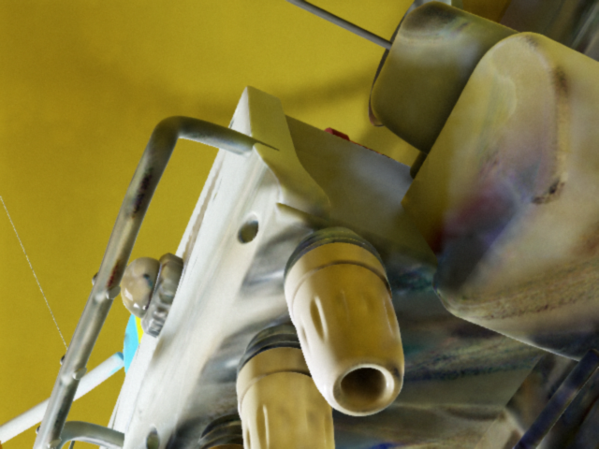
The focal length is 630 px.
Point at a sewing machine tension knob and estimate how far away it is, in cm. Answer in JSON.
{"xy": [368, 381], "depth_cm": 11.3}
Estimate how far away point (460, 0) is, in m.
0.37
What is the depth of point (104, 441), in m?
0.19
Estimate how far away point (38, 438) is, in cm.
16.2
